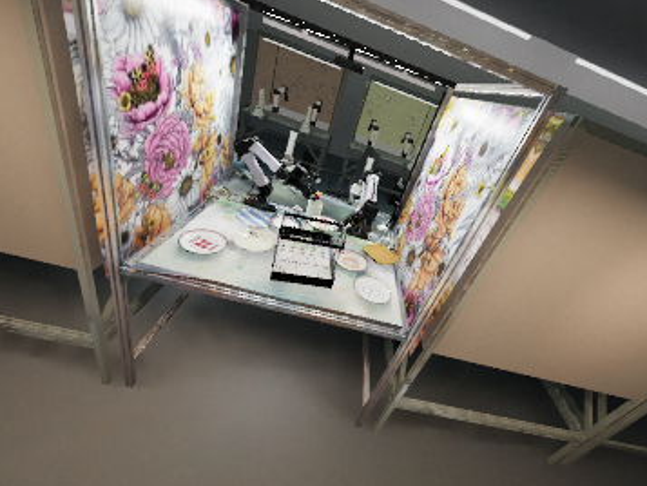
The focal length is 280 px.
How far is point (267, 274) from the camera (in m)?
1.251
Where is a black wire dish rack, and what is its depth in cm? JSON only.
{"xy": [309, 278], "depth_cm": 122.7}
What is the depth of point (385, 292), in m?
1.407
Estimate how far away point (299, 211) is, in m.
1.826
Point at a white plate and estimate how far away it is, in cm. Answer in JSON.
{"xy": [374, 291], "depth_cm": 139.7}
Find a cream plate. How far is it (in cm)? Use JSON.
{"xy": [251, 236], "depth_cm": 143.6}
